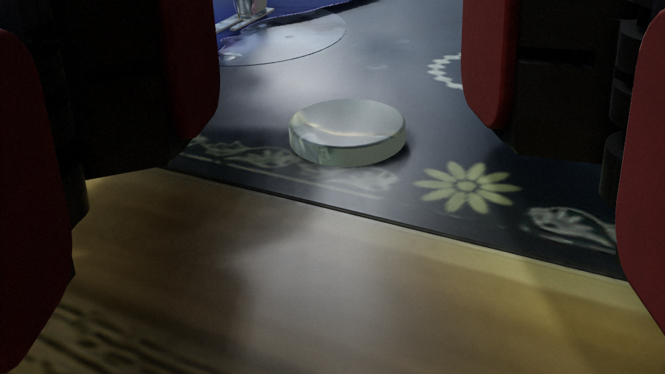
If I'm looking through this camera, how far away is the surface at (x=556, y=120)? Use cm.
12.7 centimeters.
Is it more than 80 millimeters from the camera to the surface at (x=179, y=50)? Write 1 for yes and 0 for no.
1
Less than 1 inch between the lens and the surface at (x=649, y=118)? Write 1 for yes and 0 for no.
0
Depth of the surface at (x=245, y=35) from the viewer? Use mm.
244 millimeters.
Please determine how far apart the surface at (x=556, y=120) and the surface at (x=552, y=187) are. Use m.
0.026 meters.
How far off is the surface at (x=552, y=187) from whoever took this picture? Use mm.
149 millimeters.
